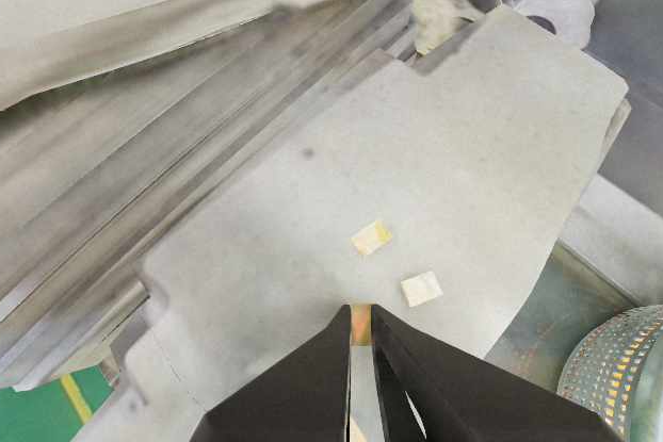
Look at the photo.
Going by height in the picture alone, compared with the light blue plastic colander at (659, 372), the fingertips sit higher.
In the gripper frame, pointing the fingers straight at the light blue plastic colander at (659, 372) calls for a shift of 15.5 cm to the right and 4.2 cm down.
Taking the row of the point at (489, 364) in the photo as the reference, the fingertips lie above it.
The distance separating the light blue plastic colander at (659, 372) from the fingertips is 16.2 cm.
